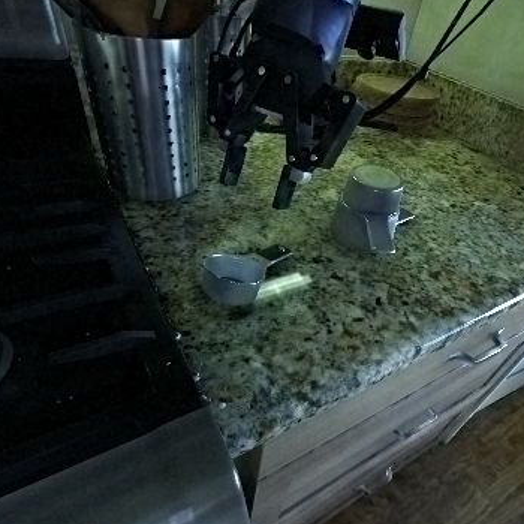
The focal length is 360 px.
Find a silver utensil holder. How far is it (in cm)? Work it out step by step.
Position in the image: (160, 98)
Edges: (134, 37), (140, 199)
Size in the image = sqrt((140 - 134)^2 + (199 - 37)^2) = 162 px
Actual size: about 17.3 cm
Distance = focal length * actual size / size in the image = 360 * 17.3 / 162 = 38.4 cm
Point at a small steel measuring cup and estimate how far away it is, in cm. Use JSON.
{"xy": [232, 288], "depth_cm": 32.4}
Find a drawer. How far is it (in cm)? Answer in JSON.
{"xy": [384, 473], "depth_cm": 97.3}
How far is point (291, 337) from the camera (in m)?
0.336
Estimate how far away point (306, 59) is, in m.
0.274
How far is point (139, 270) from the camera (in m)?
0.342
